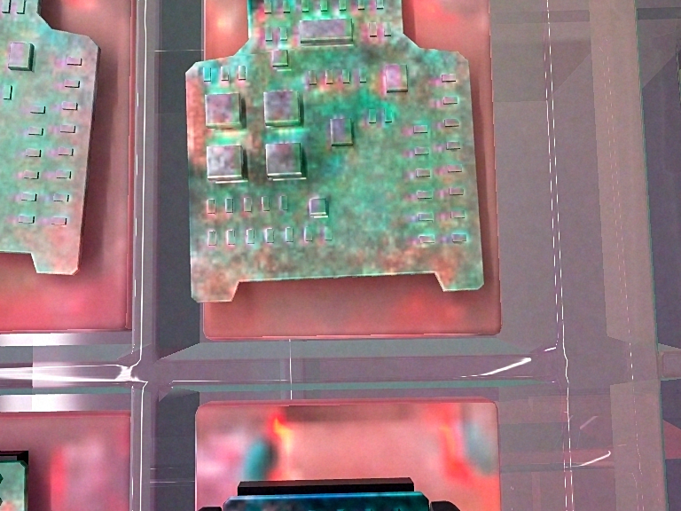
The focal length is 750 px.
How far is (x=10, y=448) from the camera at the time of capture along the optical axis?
142mm

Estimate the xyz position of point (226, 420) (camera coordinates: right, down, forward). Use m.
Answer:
(-0.022, 0.032, 0.143)

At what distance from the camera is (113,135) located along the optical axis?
14.8 centimetres

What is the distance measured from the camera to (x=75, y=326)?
0.144 metres

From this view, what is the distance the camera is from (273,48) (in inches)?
5.68

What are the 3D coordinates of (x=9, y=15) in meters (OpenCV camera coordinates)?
(-0.064, -0.046, 0.145)

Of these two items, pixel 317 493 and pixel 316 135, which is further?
pixel 316 135

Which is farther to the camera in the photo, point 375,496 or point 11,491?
point 11,491

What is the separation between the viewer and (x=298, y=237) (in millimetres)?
140

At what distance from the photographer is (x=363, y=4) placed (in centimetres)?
14.5

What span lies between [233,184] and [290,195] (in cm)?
1.1

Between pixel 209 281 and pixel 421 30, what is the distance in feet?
0.216

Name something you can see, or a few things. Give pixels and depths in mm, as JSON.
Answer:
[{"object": "green circuit board", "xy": [315, 126], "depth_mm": 143}]

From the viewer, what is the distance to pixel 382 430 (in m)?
0.143

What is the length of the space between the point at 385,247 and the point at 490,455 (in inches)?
1.75

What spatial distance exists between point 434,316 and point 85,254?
0.069m

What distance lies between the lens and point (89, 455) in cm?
14.2
